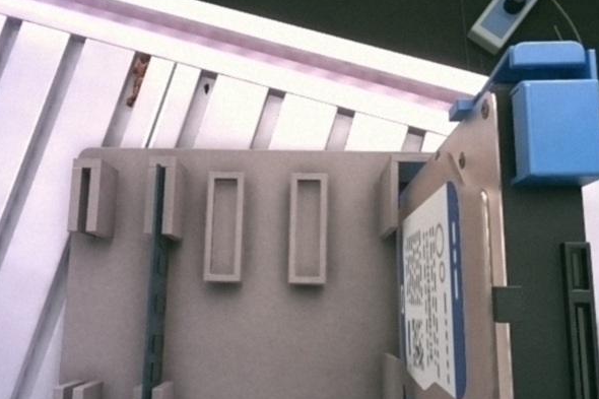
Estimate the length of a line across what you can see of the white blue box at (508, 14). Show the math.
Actual size ≈ 7.6 cm
Opposite edges: (491, 1), (520, 23)
Apparent size = √((520 - 491)² + (23 - 1)²) = 36 px
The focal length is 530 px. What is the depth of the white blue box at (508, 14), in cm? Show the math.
Distance from the camera = focal length · actual size / apparent size = 530 · 7.6 / 36 = 111.9 cm
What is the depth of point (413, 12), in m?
1.144
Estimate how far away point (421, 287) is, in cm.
20.4
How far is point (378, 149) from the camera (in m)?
0.287
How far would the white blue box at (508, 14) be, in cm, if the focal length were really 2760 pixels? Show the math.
Distance from the camera = focal length · actual size / apparent size = 2760 · 7.6 / 36 = 582.7 cm
